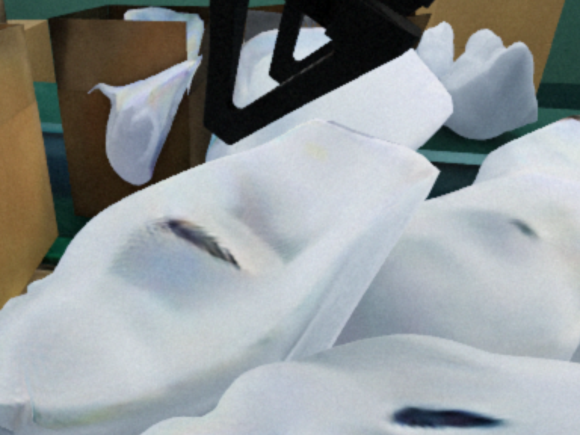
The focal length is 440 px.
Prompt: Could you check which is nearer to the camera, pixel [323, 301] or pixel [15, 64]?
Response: Pixel [323, 301]

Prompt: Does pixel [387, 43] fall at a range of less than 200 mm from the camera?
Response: Yes

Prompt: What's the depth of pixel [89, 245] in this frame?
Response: 239 mm

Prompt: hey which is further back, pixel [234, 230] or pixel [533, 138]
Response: Pixel [533, 138]

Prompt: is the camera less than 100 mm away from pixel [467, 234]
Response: No

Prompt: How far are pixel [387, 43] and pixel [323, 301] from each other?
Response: 124 mm

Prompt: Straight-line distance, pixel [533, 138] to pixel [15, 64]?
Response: 522 mm

